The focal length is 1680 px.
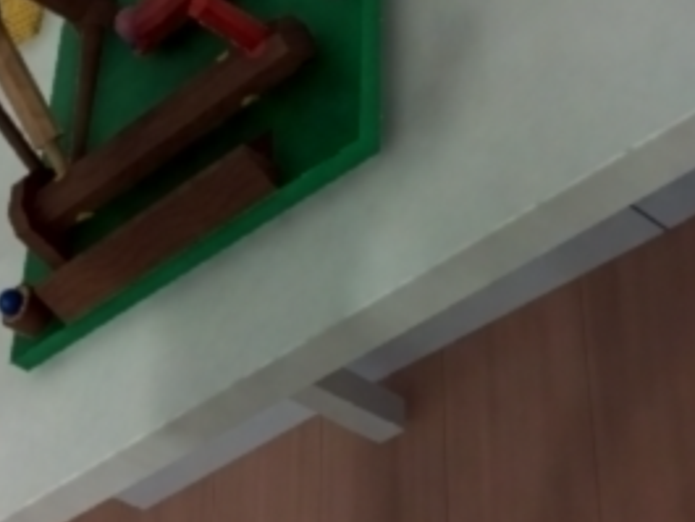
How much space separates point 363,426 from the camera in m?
1.772

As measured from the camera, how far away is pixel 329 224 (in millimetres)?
693

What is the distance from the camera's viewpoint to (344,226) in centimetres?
68.4

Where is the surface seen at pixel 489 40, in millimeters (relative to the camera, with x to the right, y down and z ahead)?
(56, -87, 663)

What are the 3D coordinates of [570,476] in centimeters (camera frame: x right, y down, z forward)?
(20.7, 20.0, 157.8)

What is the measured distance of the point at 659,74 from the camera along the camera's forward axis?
581mm

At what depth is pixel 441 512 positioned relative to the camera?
66.42 inches

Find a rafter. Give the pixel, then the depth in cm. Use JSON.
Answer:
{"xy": [17, 72], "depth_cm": 81.3}

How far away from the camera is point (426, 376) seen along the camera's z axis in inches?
70.58

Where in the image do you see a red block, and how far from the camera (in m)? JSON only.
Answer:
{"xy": [229, 17], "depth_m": 0.708}

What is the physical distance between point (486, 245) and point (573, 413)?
1014 millimetres

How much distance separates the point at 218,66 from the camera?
73.8 cm

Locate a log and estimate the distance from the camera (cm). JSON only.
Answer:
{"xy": [184, 114], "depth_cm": 75.3}

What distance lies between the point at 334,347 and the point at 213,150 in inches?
5.22

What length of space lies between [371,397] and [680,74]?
1.210 meters

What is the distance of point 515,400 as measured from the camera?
65.97 inches
